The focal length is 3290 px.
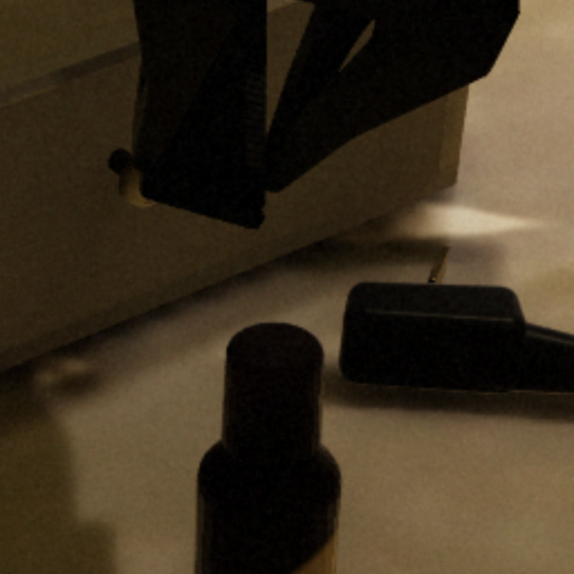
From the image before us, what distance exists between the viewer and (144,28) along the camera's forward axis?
611mm

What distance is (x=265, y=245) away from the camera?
86.2cm

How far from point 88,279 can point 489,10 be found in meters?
0.230

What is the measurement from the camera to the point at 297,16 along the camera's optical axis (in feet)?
2.692

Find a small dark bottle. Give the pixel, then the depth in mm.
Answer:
[292, 519], 705 mm

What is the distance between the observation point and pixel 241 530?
27.82 inches

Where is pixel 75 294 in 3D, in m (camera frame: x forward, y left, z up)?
(0.816, 0.053, -0.002)

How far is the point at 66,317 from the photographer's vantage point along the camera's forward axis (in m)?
0.817

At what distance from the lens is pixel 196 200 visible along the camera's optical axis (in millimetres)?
665

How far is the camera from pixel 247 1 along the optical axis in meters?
0.711

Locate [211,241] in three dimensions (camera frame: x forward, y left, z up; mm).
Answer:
(841, 19, 12)

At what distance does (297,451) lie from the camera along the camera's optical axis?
70.2cm

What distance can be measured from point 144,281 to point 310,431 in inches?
5.47
